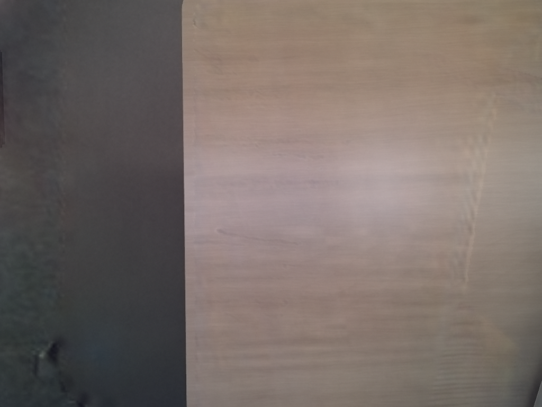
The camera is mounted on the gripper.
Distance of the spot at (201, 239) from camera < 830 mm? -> yes
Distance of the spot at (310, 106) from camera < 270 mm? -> no
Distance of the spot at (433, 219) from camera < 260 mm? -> no
